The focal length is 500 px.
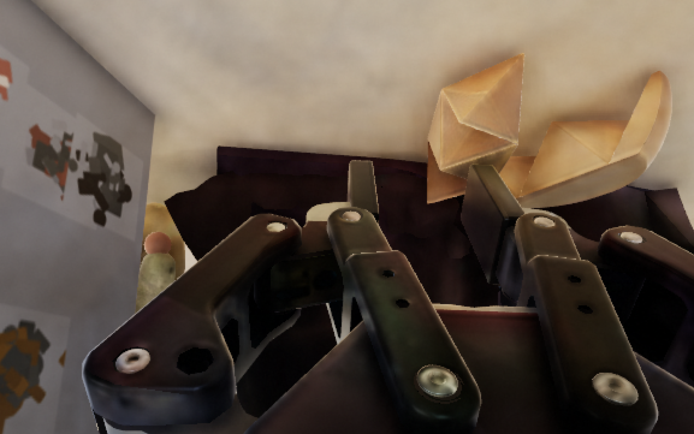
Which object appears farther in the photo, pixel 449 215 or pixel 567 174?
pixel 449 215

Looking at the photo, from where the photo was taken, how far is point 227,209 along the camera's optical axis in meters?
0.200

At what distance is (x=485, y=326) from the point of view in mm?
93

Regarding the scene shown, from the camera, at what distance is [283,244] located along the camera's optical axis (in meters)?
0.112

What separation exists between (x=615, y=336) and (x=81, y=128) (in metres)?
0.133

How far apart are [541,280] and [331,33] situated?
8.4 centimetres

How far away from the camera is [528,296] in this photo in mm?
104

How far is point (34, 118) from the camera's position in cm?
11.7

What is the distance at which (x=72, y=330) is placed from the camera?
122mm

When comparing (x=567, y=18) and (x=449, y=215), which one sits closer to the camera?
(x=567, y=18)

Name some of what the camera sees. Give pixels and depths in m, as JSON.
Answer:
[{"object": "light wooden block", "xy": [567, 178], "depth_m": 0.173}, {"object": "brown faceted block", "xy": [493, 128], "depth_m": 0.146}]

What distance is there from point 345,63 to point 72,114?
7.7 cm

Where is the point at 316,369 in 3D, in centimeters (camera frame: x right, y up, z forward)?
(-0.5, -2.5, 8.3)

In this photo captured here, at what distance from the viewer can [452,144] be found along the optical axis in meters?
0.163

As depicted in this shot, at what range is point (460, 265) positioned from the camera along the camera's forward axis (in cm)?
23.0

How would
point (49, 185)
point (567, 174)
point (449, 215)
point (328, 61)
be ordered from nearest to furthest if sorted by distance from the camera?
point (49, 185), point (328, 61), point (567, 174), point (449, 215)

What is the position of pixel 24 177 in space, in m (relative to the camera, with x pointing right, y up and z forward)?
(-0.075, 0.009, 0.112)

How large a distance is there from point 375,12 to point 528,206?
0.339ft
